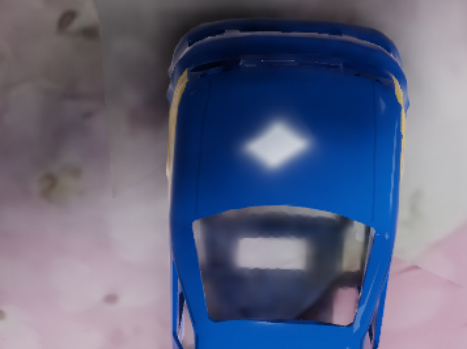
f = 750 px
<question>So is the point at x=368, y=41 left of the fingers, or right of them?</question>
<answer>right</answer>
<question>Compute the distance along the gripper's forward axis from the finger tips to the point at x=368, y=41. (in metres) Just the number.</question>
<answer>0.050</answer>
